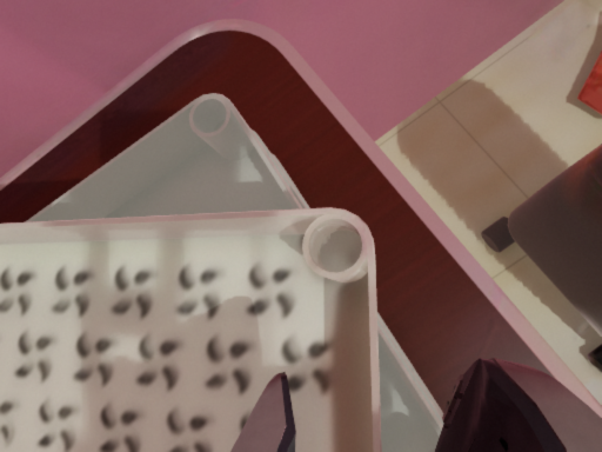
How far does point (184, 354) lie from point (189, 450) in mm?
31

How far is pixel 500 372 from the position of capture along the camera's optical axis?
0.071 metres

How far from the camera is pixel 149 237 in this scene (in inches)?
5.77

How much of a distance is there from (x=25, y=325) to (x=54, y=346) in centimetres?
1.7

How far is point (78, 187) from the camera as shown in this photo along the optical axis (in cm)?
16.8

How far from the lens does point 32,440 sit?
0.486ft

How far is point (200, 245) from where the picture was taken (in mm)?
147

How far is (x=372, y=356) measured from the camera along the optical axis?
0.329 ft

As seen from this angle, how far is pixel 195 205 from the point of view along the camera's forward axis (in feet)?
0.613

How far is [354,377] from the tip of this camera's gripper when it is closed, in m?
0.026

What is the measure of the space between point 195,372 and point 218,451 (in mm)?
26

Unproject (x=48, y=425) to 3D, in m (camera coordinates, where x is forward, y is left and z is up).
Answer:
(0.148, 0.094, -0.074)

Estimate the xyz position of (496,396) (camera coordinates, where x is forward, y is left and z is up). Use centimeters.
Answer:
(6.9, -3.4, -2.9)

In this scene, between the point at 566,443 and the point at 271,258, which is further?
the point at 271,258

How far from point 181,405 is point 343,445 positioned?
5.7cm

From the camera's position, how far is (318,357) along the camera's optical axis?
0.131 metres

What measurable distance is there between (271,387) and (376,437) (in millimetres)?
31

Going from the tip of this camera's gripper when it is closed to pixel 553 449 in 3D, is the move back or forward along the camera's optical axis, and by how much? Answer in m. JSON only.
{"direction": "back", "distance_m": 0.044}

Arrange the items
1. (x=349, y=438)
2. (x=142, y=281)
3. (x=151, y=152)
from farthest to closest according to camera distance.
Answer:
(x=151, y=152), (x=142, y=281), (x=349, y=438)

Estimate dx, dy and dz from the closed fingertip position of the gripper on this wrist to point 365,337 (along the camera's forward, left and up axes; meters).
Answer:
(0.026, -0.005, 0.003)

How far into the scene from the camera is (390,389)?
0.509ft

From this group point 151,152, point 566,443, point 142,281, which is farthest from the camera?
point 151,152

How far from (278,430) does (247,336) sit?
0.059 meters

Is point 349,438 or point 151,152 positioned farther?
point 151,152

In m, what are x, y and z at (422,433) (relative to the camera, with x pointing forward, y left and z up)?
(0.150, -0.046, -0.078)

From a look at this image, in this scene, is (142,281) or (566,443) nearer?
(566,443)

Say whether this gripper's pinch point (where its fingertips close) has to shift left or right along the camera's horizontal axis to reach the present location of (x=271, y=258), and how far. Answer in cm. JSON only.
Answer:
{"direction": "left", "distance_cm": 2.6}
